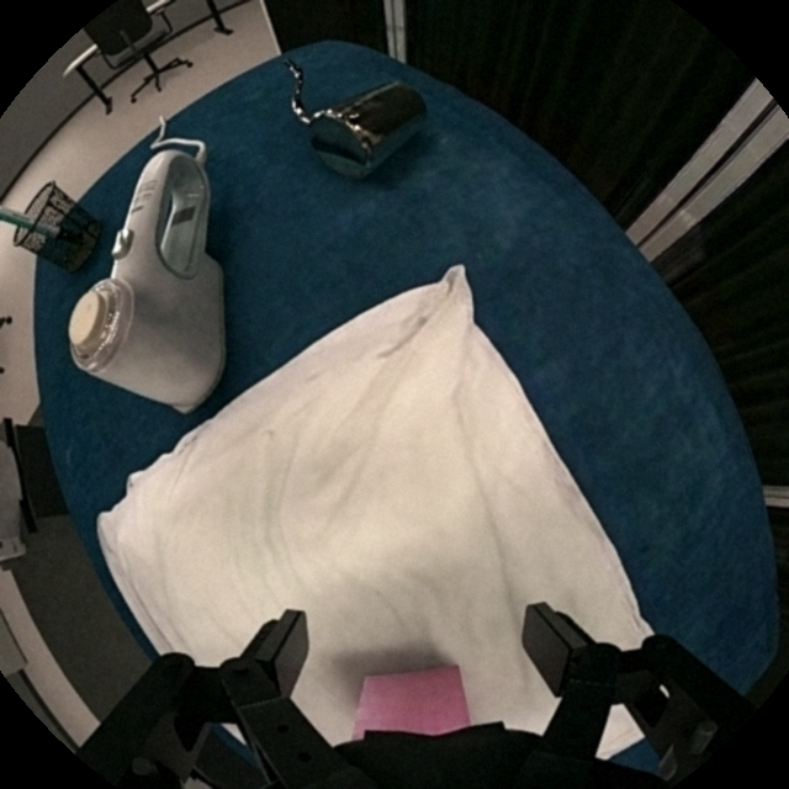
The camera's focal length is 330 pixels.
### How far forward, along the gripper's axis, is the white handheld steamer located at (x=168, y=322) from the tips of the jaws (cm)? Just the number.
3.9

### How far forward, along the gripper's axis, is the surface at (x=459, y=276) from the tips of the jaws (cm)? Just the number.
9.1

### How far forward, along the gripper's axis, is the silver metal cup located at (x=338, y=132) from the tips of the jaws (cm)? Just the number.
4.7

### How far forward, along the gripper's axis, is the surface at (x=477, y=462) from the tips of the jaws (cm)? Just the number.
8.9

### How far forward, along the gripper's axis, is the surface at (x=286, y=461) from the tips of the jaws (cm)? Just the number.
9.4

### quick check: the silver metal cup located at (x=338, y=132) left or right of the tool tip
left

